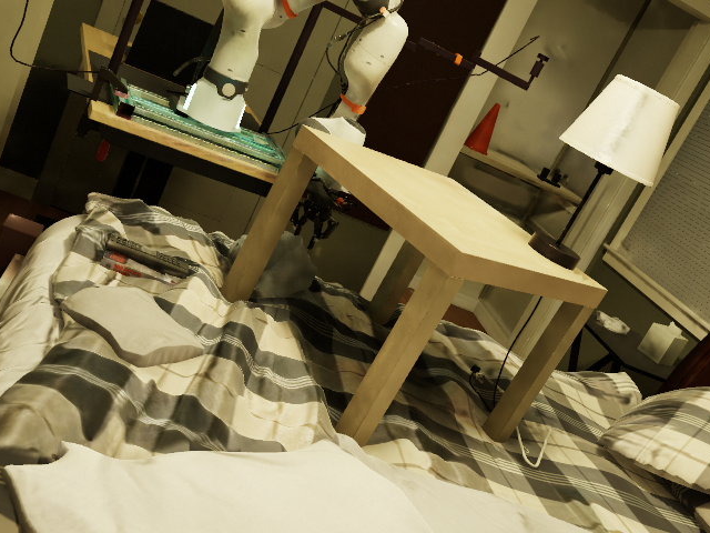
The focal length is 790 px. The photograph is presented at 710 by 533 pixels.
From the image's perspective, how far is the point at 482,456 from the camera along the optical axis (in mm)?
1743

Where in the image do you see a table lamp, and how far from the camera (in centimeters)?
(609,138), 163.6 centimeters

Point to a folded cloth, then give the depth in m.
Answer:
(128, 338), 1.322 m

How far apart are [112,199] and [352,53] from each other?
2.332 ft

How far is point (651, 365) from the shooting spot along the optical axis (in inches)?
121.37

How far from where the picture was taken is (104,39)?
283.3 centimetres

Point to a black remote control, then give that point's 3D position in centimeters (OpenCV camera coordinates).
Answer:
(149,260), at (-43.7, -1.3, 168.3)

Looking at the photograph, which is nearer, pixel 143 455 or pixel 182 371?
pixel 143 455

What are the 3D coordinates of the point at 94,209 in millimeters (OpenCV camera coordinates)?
(-599, -131, 1823)

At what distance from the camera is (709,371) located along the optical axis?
2.638 m

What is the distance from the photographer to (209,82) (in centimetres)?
209.7

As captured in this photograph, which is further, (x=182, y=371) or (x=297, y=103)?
(x=297, y=103)

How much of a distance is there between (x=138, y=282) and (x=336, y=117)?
775 mm

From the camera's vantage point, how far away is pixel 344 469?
1.211 meters

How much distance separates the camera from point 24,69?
2.993 meters

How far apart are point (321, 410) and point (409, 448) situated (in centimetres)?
20.5

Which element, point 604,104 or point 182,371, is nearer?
point 182,371

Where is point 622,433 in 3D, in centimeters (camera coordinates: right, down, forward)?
(68.6, 42.8, 203.6)

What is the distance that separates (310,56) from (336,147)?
188.7cm

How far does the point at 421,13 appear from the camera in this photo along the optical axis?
3467 mm
